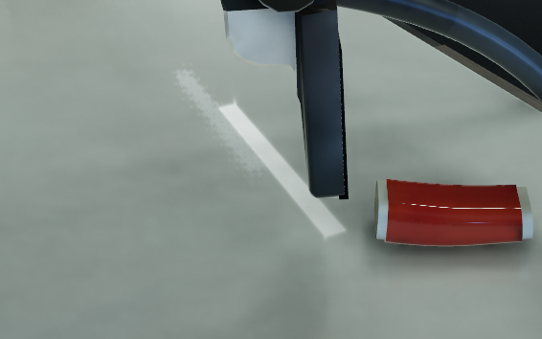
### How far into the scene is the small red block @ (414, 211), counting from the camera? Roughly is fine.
Somewhere near 6 inches.

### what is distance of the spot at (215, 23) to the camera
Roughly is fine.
Maybe 12 inches.

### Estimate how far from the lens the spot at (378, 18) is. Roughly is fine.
Estimated at 11 inches.

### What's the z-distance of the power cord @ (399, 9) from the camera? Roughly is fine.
Estimated at 8 inches.

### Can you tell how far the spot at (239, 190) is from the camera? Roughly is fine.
8 inches.

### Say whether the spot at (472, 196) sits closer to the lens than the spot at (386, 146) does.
Yes

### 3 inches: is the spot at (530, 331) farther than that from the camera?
Yes

